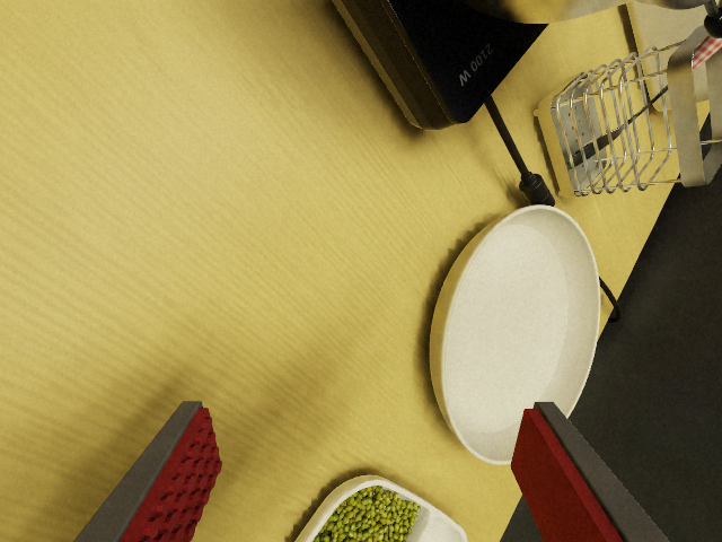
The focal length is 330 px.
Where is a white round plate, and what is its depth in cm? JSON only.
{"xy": [520, 273], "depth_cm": 29.8}
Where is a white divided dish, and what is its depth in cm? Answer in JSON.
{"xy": [438, 526], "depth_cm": 27.0}
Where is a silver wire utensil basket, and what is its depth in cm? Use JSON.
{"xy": [690, 147], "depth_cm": 22.7}
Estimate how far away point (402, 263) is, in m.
0.23
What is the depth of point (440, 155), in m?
0.24
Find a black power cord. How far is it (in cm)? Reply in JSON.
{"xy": [534, 193], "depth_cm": 26.2}
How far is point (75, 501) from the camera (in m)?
0.15
